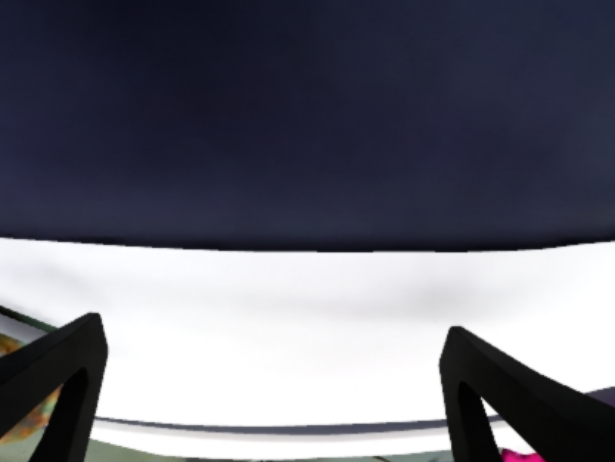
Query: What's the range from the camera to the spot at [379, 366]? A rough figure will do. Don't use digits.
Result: seven inches
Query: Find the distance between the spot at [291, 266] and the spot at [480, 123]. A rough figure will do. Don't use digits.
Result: two inches
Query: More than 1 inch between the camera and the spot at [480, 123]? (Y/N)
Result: Y
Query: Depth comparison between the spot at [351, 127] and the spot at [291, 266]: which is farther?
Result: the spot at [291, 266]
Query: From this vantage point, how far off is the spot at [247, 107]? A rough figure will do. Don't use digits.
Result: two inches
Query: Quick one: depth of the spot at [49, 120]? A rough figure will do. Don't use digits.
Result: two inches
